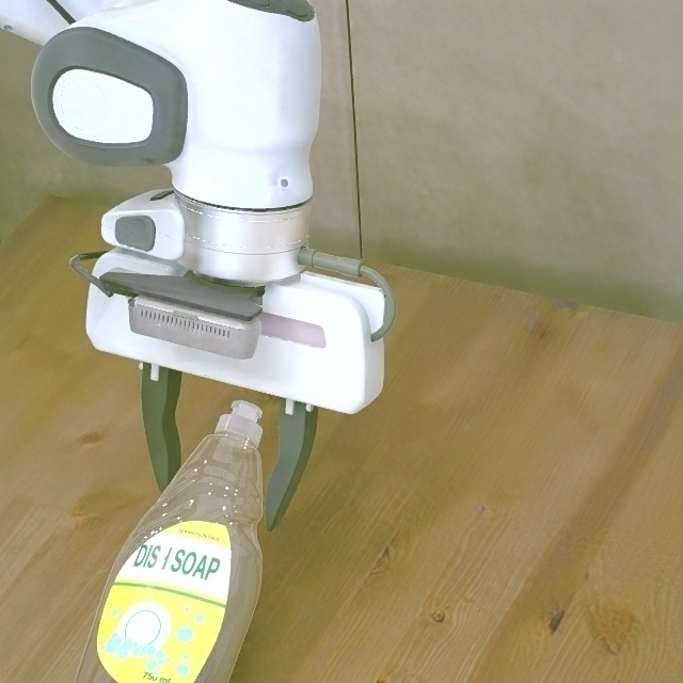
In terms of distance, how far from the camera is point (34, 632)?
1.595m

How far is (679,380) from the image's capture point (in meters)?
1.773

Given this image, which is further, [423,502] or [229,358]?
[423,502]

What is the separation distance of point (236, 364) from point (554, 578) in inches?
11.28

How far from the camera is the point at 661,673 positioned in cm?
152.5

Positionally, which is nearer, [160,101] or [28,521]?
[160,101]

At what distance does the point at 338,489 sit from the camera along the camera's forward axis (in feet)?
5.564

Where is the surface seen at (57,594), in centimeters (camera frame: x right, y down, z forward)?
(-19.8, 17.6, 162.4)

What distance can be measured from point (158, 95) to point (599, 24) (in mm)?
487

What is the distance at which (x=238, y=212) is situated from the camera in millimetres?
1424

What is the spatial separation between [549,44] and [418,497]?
376 mm

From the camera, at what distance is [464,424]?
1747 mm

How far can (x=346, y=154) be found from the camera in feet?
6.348

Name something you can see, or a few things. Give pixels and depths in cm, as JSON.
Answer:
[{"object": "dish soap bottle", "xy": [206, 558], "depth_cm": 148.9}]

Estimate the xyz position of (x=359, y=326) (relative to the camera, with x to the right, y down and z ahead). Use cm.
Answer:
(1.1, -1.0, 144.1)

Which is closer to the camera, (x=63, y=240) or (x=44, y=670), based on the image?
(x=44, y=670)

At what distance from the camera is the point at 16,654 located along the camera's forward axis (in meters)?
1.578

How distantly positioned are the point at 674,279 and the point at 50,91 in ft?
2.118
